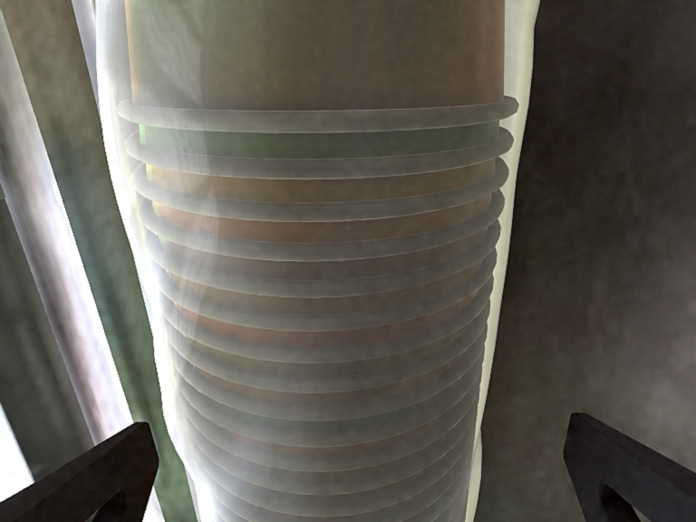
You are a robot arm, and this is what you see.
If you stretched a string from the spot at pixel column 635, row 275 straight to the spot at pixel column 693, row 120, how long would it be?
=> I get 4 centimeters.
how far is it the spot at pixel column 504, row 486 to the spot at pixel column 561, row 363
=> I get 6 centimeters.
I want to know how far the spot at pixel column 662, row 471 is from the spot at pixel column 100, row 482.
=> roughly 10 centimeters
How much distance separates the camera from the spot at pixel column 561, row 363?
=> 13 centimeters or so.
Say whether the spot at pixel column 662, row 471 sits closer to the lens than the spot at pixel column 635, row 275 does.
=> yes
